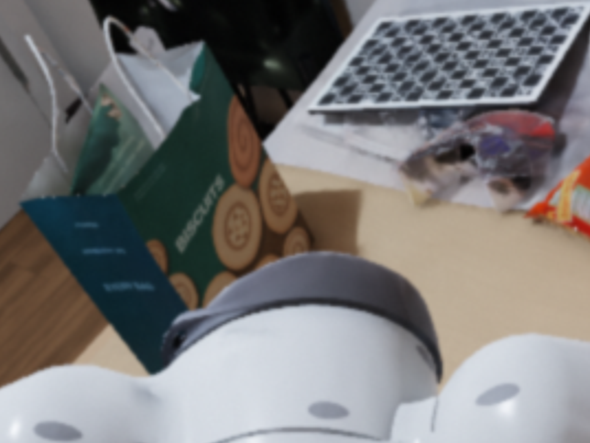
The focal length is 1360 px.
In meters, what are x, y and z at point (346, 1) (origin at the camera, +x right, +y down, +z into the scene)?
(0.087, -0.363, 2.269)

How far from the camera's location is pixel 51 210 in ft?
4.09

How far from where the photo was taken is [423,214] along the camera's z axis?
1443mm

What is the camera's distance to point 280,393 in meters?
0.54

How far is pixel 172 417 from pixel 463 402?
12.4 centimetres

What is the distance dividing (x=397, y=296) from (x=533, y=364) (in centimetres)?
9.4

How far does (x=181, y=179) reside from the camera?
126.6 centimetres

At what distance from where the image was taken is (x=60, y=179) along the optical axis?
51.16 inches

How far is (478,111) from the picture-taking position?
1.53m

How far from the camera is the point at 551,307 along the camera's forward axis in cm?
127.7

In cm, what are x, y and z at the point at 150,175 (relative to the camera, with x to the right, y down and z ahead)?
(-12.7, -4.0, 122.5)

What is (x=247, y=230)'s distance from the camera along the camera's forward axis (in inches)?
53.79

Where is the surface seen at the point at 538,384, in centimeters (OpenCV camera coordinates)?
(9.0, 6.0, 49.3)

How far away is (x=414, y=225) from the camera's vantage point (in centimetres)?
143.6
